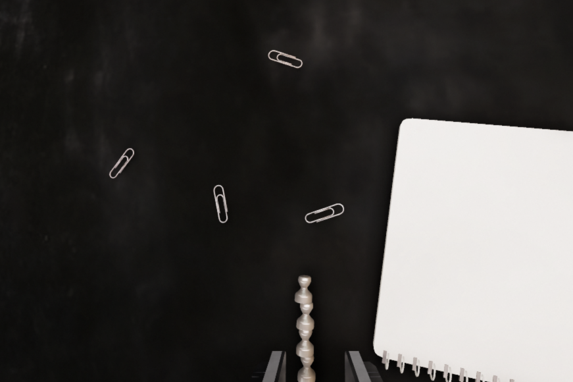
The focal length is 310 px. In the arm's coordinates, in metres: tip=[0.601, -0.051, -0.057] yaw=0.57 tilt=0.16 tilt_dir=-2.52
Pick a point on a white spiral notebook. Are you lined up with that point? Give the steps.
White spiral notebook: pixel (534, 208)
Where the gripper would land: (324, 343)
Offset right in the picture ≈ 0.121 m
Offset up in the picture ≈ 0.084 m
Picture right, in the arm's axes = (cos(yaw), sin(yaw)) = (cos(0.57), sin(0.57)) = (0.842, 0.540)
Picture up, in the arm's axes = (-sin(yaw), cos(yaw)) = (-0.540, 0.842)
Move = offset right · picture right + offset up · picture up = 0.121 · (0.842, 0.540) + 0.084 · (-0.540, 0.842) = (0.057, 0.136) m
Target = tip + move = (0.601, -0.051) + (0.057, 0.136) = (0.658, 0.085) m
Length of the move = √(0.057² + 0.136²) = 0.147 m
Lined up (within 0.02 m)? 0.147 ≥ 0.02, so no
